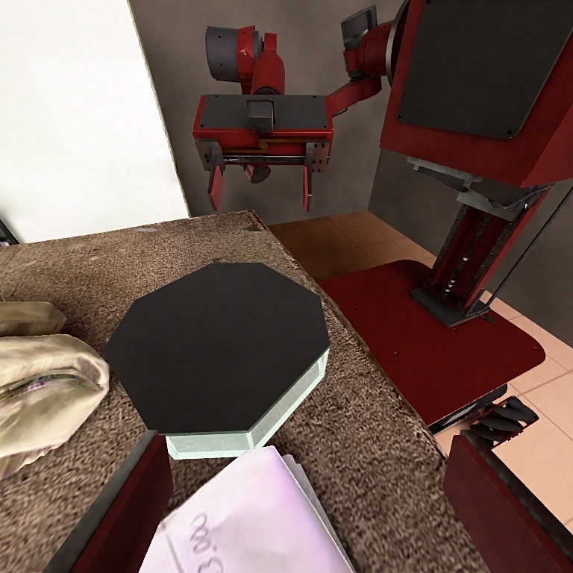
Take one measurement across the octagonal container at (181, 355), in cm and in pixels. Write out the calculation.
Physical size ≈ 13.4 cm
Opposite edges: (136, 409), (321, 301)
Apparent size = √((321 - 136)² + (409 - 301)²) = 214 px
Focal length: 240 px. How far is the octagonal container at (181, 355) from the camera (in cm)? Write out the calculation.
Distance from the camera = focal length · physical size / apparent size = 240 · 13.4 / 214 = 15.0 cm
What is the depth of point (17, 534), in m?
0.120
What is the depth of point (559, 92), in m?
0.283
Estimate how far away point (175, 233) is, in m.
0.362
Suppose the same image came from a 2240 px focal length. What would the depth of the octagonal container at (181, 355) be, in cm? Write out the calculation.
Distance from the camera = focal length · physical size / apparent size = 2240 · 13.4 / 214 = 140.3 cm
